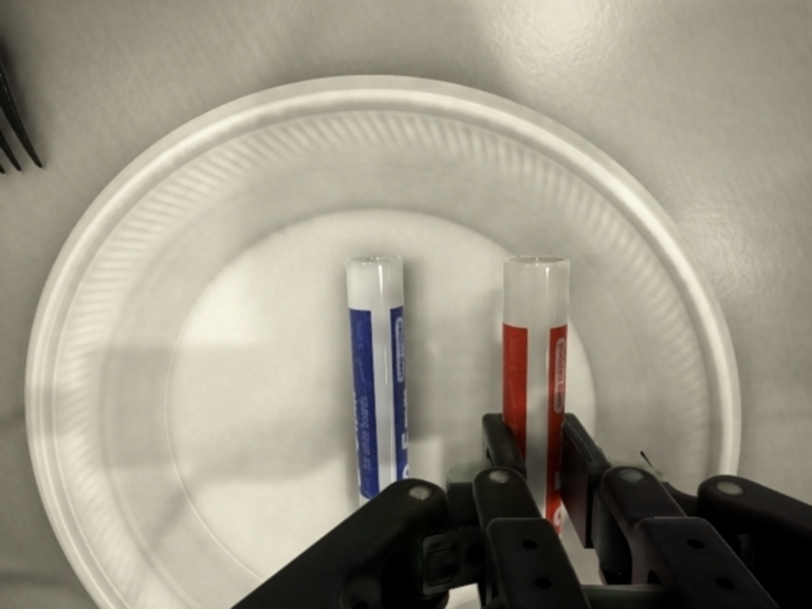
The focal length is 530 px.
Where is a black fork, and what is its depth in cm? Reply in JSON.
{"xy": [16, 120], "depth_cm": 16.8}
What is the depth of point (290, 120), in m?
0.15
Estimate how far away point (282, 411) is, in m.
0.19
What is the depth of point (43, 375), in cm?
16.5
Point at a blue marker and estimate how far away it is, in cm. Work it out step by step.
Position in the image: (388, 426)
Edges: (353, 381), (405, 378)
Span in the image = sqrt((405 - 353)^2 + (381 - 378)^2) = 52 px
Real span: about 1.7 cm
Distance = focal length * real span / span in the image = 530 * 1.7 / 52 = 17.3 cm
